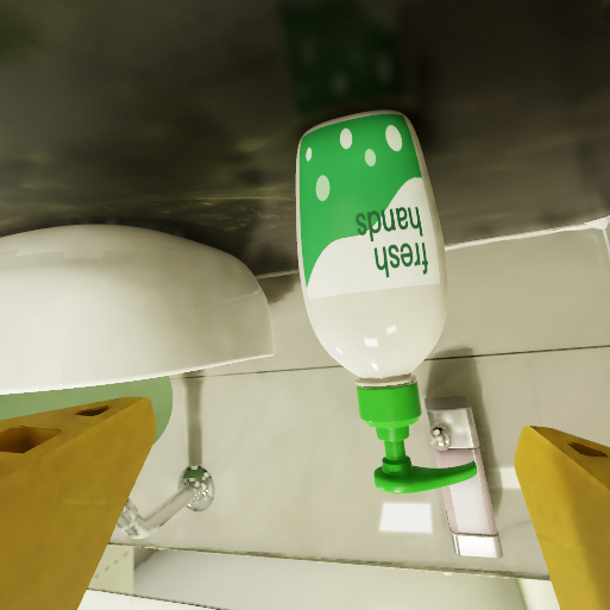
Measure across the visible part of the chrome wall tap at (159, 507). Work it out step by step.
Real size ~ 15.4 cm
Endpoints: (120, 528), (212, 480)
Apparent size = sqrt((212 - 120)**2 + (528 - 480)**2) = 104 px
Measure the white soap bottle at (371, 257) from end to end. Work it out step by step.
Real size ~ 12.9 cm
Endpoints: (347, 115), (393, 387)
Apparent size = sqrt((393 - 347)**2 + (387 - 115)**2) = 276 px
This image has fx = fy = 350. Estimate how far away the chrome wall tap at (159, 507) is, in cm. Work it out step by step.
Depth = focal length * real size / apparent size = 350 * 15.4 / 104 = 51.8 cm
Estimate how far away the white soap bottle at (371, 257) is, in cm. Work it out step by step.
Depth = focal length * real size / apparent size = 350 * 12.9 / 276 = 16.4 cm
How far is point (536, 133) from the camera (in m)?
0.214
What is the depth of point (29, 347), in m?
0.223
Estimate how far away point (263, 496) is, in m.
0.553
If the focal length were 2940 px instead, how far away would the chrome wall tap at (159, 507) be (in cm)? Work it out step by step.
Depth = focal length * real size / apparent size = 2940 * 15.4 / 104 = 435.3 cm
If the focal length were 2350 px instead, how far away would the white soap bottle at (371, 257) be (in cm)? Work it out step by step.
Depth = focal length * real size / apparent size = 2350 * 12.9 / 276 = 109.8 cm
